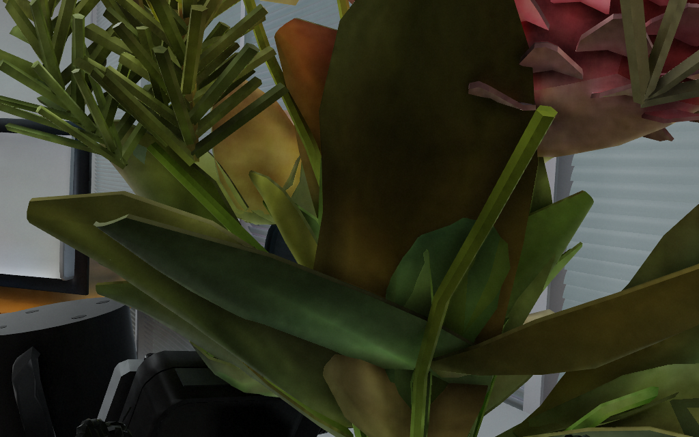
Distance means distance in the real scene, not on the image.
Point (239, 217) lies at a distance from point (37, 358) of about 9.5 cm.
The camera's distance to point (239, 217) is greater than its distance to point (440, 107) by 7.8 cm.
The distance between the camera and point (136, 416) comes out to 13.1 cm.
Comparing point (198, 51) with point (37, 358), the nearer to the camera is point (198, 51).
The distance between the camera and point (123, 65) comes out to 9.8 cm.
Point (316, 233) appears at a camera distance of 11.1 cm.
The vector from point (136, 416) to point (440, 107) has a length of 10.4 cm.
